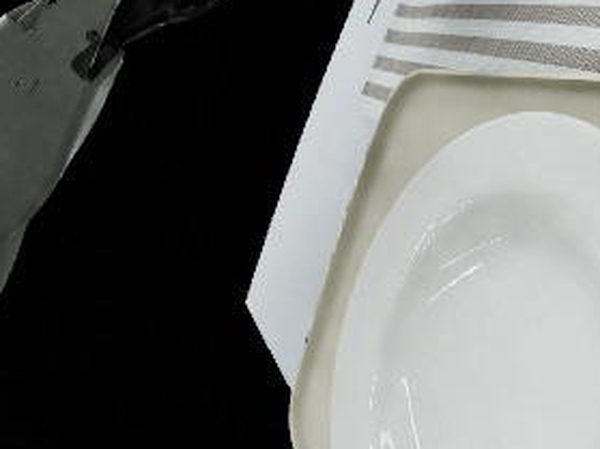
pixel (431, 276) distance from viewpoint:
273 millimetres
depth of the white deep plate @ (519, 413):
208 millimetres
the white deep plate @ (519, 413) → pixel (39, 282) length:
1610 millimetres
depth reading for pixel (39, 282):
1587 millimetres
